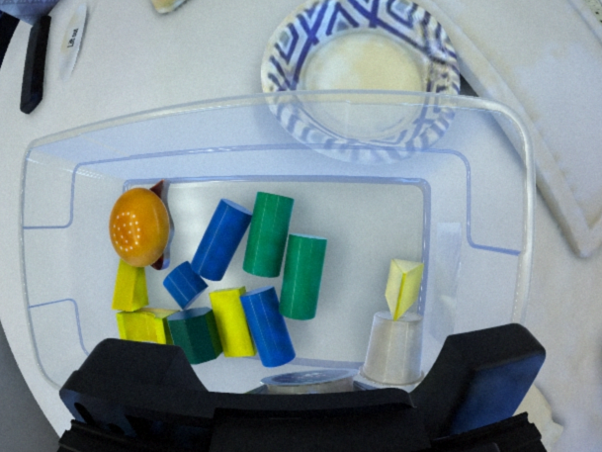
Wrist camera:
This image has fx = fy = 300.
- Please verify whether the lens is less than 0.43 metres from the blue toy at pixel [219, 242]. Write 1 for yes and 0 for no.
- 1
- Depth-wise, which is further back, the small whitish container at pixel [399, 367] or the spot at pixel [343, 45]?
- the spot at pixel [343, 45]
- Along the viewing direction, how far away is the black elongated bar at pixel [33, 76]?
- approximately 0.290 metres
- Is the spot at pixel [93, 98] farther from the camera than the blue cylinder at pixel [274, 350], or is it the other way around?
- the spot at pixel [93, 98]
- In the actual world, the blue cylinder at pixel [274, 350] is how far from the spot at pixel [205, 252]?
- approximately 0.091 metres
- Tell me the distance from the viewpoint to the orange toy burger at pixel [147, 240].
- approximately 0.231 metres
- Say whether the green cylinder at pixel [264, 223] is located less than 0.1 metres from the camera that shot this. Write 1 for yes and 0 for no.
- 0
